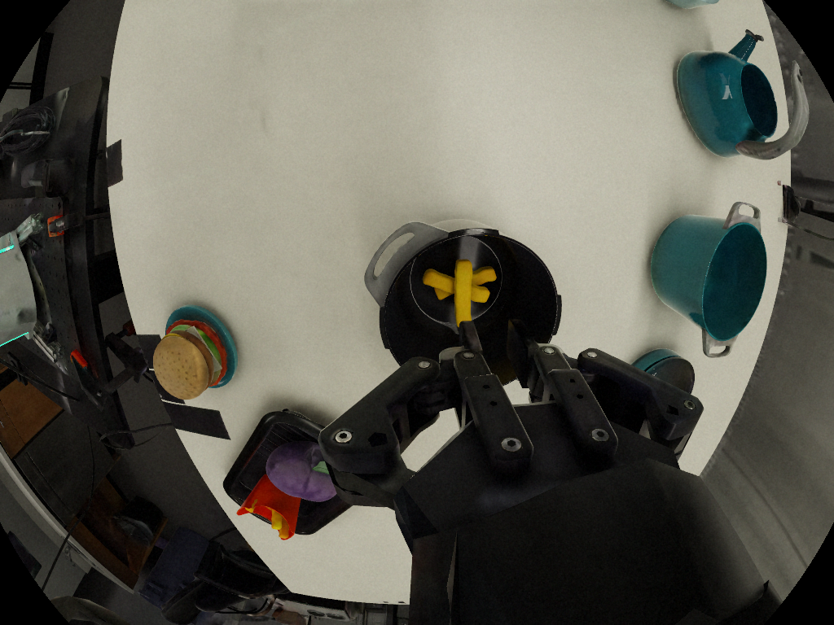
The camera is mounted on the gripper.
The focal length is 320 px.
remaining stroke from the jaw tips to the point at (179, 177)	10.5 cm.
gripper tip distance to the toy hamburger seen at (187, 372)	26.0 cm.
the teal kettle seen at (717, 112) gripper-relative location	23.9 cm to the right, 19.1 cm up and 6.7 cm forward.
gripper lateral delta to the teal pot seen at (696, 282)	19.1 cm to the right.
forward end effector travel left to the point at (144, 76)	10.4 cm.
the tomato slice seen at (224, 354) left or right of hand	Left.
L/R offset from the jaws to the yellow french fry seen at (461, 298)	0.8 cm to the left.
